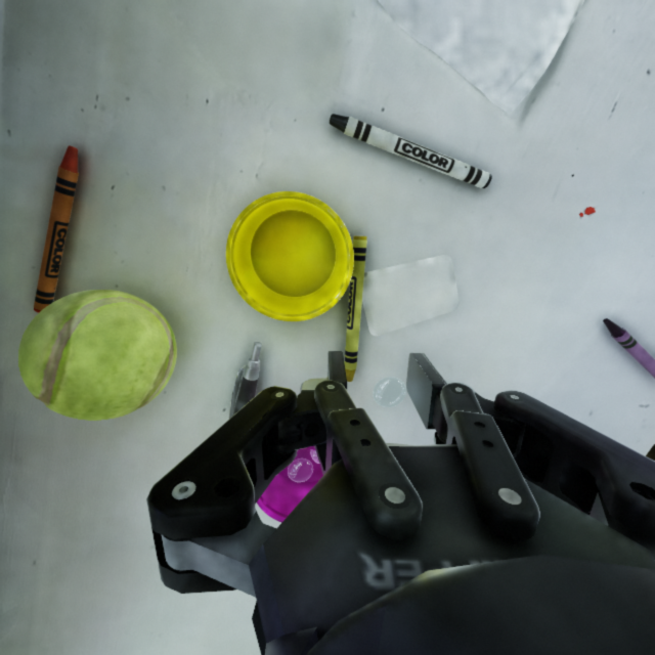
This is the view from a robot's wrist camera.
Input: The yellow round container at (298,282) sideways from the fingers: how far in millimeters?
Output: 40 mm to the left
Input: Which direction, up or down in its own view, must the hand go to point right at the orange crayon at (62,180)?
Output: Up
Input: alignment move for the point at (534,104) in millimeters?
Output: 83 mm to the right; 131 mm up
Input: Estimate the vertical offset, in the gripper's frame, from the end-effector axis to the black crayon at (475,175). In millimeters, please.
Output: 97 mm up
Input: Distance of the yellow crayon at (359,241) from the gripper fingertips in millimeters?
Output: 69 mm
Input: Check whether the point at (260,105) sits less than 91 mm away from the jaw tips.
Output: Nope
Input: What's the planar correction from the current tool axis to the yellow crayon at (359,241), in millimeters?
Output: 6 mm to the left; 64 mm up
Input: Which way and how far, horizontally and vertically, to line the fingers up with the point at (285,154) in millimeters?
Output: 45 mm to the left; 107 mm up
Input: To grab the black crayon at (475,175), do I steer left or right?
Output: Right
